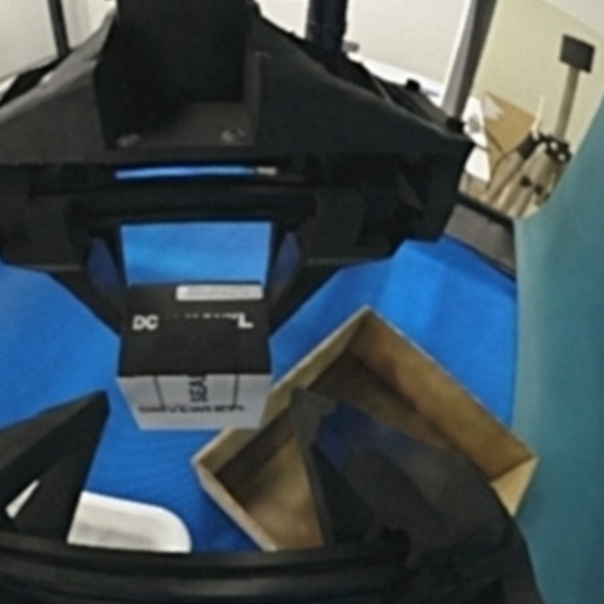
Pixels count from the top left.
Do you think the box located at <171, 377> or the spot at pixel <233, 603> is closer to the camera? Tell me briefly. Pretty sure it's the spot at pixel <233, 603>.
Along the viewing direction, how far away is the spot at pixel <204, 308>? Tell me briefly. Estimated at 14.9 cm.
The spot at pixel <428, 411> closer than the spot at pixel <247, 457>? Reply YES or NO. NO
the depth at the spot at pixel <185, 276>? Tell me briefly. Roughly 43.0 cm.
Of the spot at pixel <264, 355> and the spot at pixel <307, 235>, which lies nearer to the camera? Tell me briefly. Closer: the spot at pixel <307, 235>
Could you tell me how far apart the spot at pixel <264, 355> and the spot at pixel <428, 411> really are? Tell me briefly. Around 27.9 cm, point to point.
